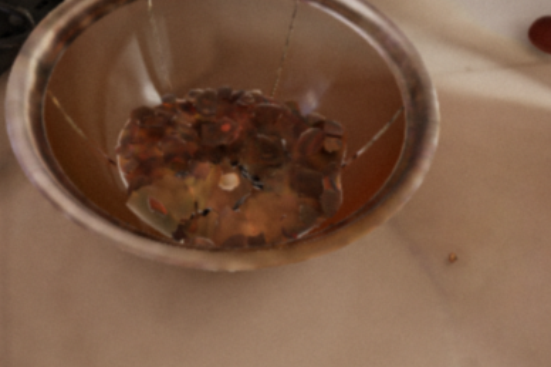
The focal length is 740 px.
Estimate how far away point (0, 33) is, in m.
0.45
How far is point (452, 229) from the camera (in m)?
0.43
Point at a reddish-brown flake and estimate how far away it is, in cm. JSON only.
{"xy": [178, 154], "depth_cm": 39.2}
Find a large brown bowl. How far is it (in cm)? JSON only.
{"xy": [308, 49], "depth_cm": 43.2}
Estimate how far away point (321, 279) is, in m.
0.39
